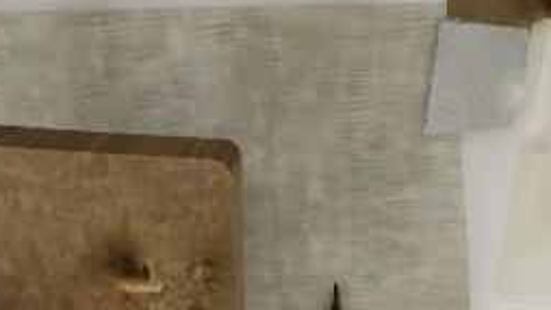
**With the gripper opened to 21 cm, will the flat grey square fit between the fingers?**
Yes.

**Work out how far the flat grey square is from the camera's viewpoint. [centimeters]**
48.6

